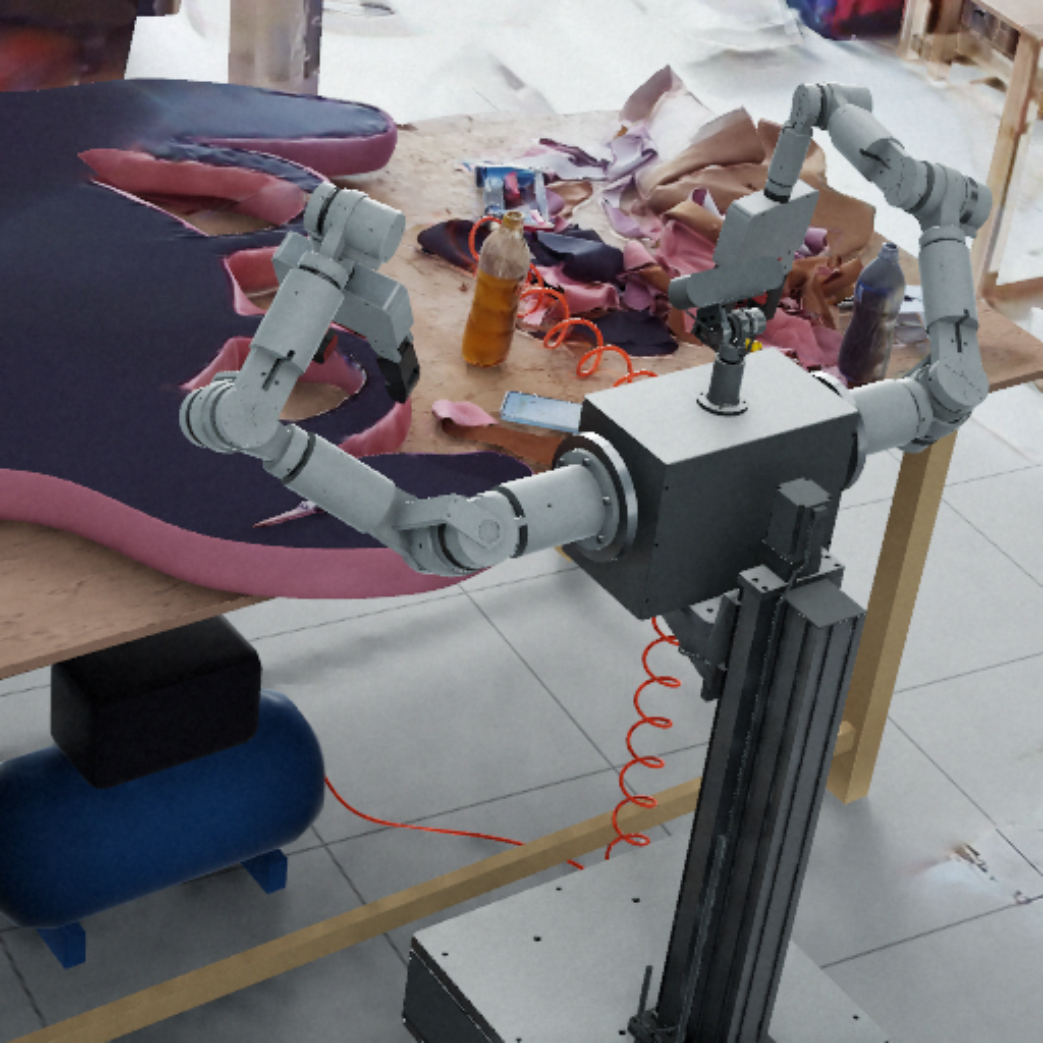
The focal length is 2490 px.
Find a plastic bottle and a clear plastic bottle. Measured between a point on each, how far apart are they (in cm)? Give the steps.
Plastic bottle: pixel (879, 322), depth ≈ 402.3 cm
Clear plastic bottle: pixel (493, 347), depth ≈ 395.8 cm
Difference in the image plane ≈ 62.3 cm
Depth difference = 402.3 − 395.8 = 6.5 cm
Straight-line distance = √(difference in the image plane² + depth difference²) = √(62.3² + 6.5²) = 62.6 cm
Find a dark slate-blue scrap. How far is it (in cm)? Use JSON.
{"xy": [589, 257], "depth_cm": 421.6}
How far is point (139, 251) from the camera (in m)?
4.01
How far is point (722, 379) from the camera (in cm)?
317.5
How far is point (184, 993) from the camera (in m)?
3.91
